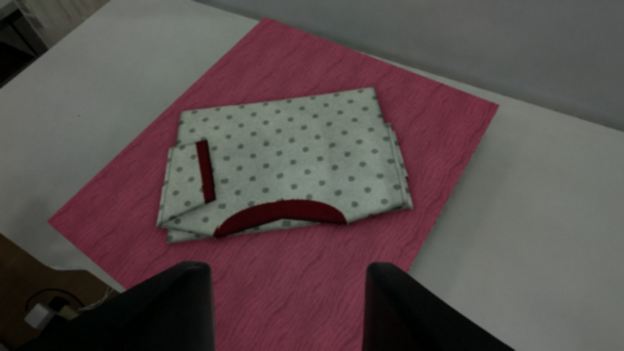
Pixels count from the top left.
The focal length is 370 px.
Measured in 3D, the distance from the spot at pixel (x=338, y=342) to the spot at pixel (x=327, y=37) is 59.0 cm.
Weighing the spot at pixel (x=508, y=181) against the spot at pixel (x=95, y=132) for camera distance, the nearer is the spot at pixel (x=508, y=181).
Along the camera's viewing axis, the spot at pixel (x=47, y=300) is 129.0 cm out.
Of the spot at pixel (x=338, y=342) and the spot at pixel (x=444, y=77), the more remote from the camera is the spot at pixel (x=444, y=77).
